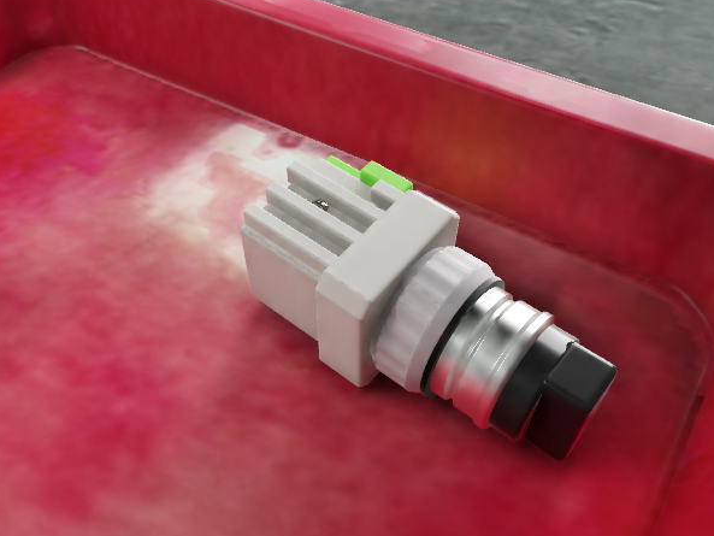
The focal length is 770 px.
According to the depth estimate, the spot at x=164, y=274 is 7.0 in from the camera.
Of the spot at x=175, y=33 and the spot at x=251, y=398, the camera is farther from the spot at x=175, y=33.
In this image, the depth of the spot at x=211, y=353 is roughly 6.4 in.
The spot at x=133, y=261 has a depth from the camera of 7.1 in.
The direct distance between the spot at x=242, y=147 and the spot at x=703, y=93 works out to 5.0 in.
